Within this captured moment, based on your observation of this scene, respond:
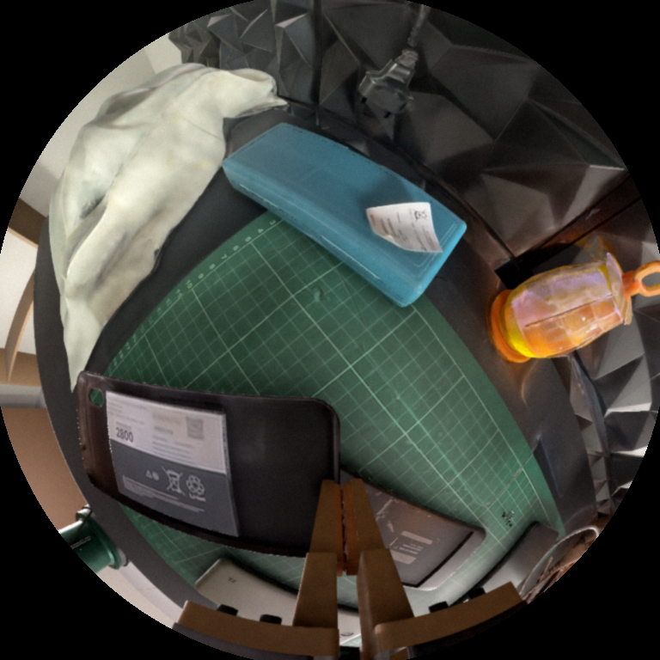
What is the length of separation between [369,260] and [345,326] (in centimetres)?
3.9

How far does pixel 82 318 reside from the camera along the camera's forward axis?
0.116m

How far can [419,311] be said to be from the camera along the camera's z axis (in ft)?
0.429

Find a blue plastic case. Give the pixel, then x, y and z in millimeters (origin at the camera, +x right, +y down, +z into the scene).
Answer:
(381, 241), at (26, -44, 109)

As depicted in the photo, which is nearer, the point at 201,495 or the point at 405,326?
the point at 201,495

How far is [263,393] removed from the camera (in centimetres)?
12.2

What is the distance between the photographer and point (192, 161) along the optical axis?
13.3 centimetres

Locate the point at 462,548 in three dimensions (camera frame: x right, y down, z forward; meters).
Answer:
(0.093, 0.153, 0.092)

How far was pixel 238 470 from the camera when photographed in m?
0.077

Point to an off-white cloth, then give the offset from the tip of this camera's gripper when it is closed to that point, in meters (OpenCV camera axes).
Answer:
(151, 149), offset (-0.140, -0.200, 0.028)

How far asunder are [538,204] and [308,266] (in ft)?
0.509

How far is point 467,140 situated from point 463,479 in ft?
0.715

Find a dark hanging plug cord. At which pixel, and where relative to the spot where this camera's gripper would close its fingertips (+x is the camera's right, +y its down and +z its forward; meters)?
(386, 90), offset (0.028, -0.201, 0.007)

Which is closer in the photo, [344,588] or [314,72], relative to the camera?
[344,588]

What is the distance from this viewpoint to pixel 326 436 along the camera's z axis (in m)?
0.080

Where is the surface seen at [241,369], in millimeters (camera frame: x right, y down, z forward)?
(-50, 22, 124)

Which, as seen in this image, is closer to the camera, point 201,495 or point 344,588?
point 201,495

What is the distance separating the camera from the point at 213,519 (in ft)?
0.224

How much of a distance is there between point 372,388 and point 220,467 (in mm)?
85

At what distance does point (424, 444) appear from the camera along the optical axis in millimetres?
116
